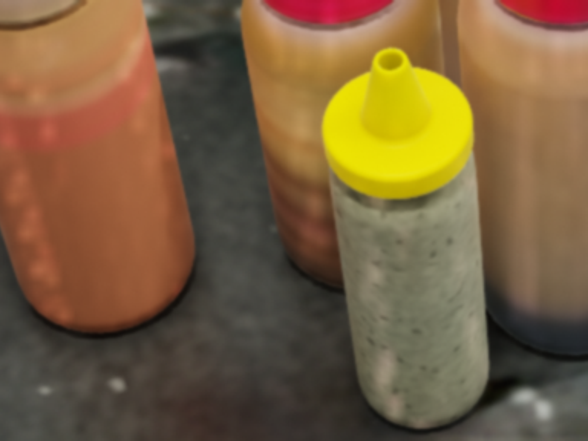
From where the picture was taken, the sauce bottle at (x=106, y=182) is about 0.786 meters away.
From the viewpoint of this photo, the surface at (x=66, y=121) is 0.757 meters away.
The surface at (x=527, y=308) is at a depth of 0.806 meters.
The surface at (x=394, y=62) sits 0.700 meters from the camera.
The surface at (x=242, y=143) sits 0.905 meters from the camera.
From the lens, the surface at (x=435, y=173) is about 0.703 meters away.
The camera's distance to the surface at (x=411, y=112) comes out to 0.701 meters.
